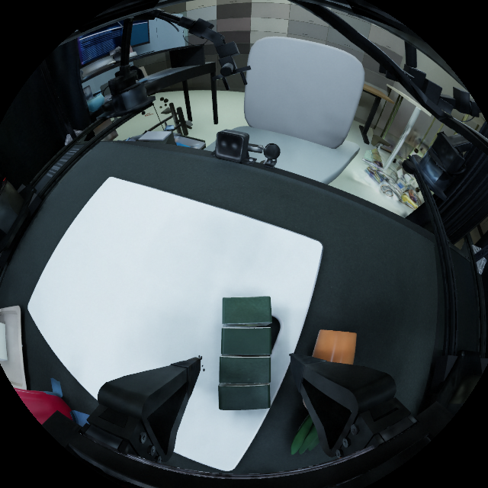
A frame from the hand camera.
1. hand lined up w/ the sushi slice at (256, 316) to within 1 centimeter? True or false?
False
2. Report the horizontal and vertical correction that brings the gripper in line with the spot at (224, 162). Measure in centimeters. No need to be exact.
3 centimeters to the left, 21 centimeters up
3. Does the spot at (111, 355) lie closer than 23 centimeters to the tips of the claw? True or false?
True
4. Are my finger tips less than 7 centimeters off from the spot at (287, 342)? True or false?
True
